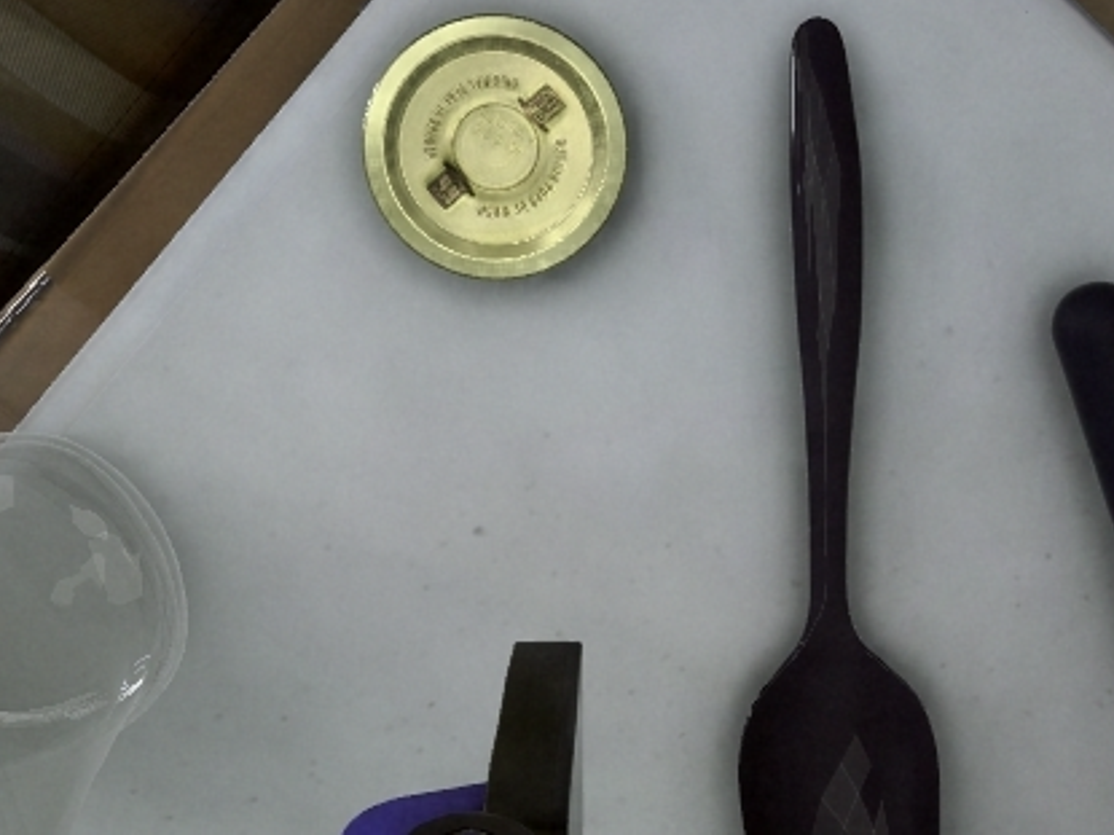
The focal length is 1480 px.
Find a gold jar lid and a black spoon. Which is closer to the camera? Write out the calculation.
Gold jar lid: at (503, 116), depth ~ 36.3 cm
Black spoon: at (801, 758), depth ~ 40.3 cm
Comparison: 36.3 < 40.3
Answer: gold jar lid
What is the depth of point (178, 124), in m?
0.40
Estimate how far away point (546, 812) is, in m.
0.12
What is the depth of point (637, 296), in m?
0.38
